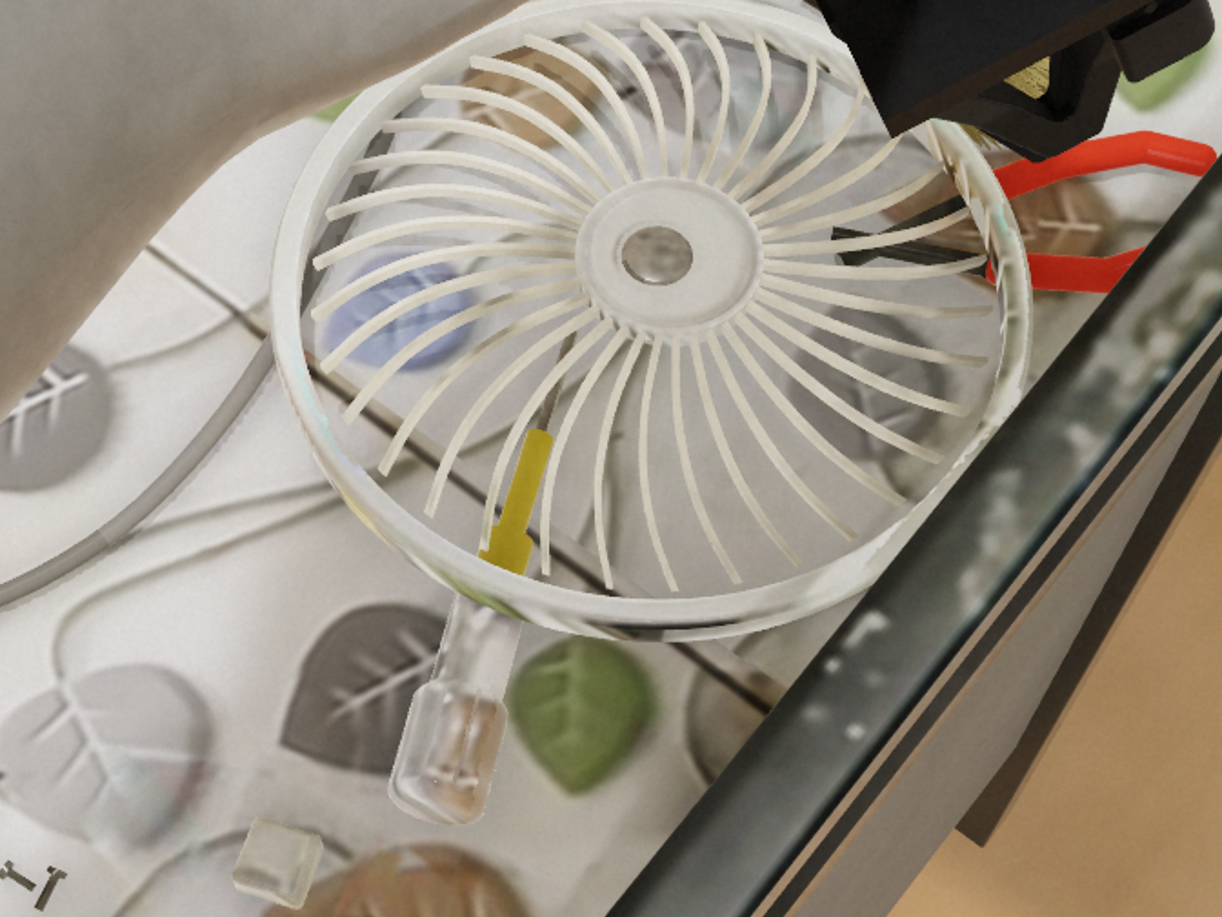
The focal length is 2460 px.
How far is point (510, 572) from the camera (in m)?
0.584
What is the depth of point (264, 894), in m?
0.577
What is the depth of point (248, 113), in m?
0.298
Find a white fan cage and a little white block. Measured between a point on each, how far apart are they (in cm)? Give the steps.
White fan cage: pixel (708, 244), depth ≈ 61.1 cm
Little white block: pixel (297, 854), depth ≈ 57.7 cm
Offset in the image plane ≈ 17.8 cm
Depth offset = 61.1 - 57.7 = 3.4 cm
Straight-line distance = sqrt(offset in the image plane^2 + depth offset^2) = sqrt(17.8^2 + 3.4^2) = 18.1 cm
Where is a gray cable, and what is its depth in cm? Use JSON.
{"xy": [6, 592], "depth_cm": 60.1}
